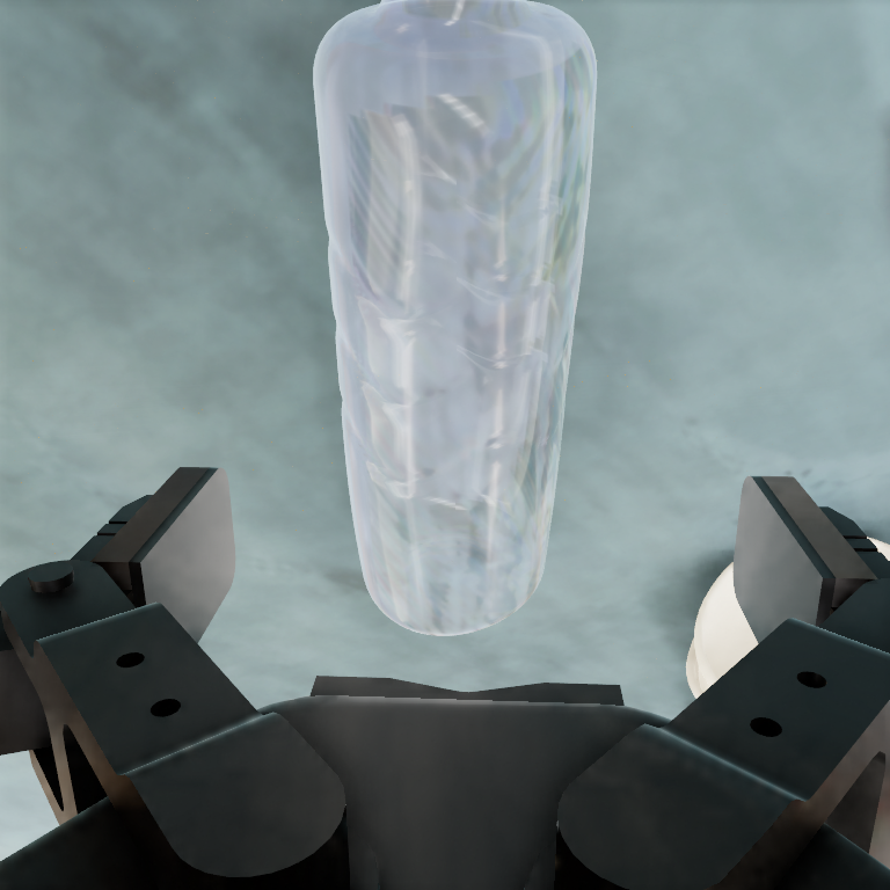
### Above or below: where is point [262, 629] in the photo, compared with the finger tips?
below

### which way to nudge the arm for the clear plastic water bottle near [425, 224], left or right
left

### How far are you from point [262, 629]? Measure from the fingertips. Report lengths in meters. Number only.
0.202

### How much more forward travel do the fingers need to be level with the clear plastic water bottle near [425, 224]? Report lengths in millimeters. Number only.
26

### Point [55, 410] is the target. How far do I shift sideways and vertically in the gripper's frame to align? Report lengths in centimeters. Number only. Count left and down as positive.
13.2, 1.9

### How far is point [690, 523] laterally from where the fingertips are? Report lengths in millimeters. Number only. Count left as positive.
-66

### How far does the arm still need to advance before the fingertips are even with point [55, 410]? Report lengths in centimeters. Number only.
10.7

